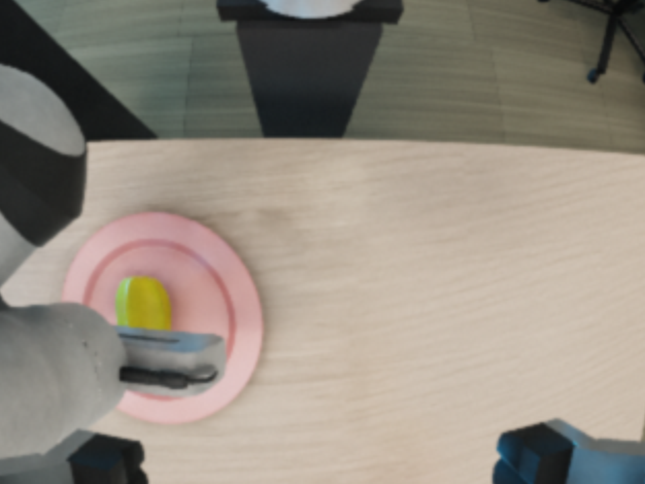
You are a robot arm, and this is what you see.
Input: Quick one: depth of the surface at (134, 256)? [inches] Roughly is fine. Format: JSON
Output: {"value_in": 17}
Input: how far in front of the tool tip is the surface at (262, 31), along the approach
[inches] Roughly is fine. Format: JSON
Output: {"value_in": 10}
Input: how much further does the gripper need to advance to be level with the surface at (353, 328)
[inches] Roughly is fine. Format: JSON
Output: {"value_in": 14}
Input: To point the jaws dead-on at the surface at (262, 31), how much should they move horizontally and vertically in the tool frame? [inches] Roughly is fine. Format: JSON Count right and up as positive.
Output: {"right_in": -2, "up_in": 10}
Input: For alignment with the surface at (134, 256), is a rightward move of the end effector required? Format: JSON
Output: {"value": false}
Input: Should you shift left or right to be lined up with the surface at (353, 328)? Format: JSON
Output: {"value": "right"}
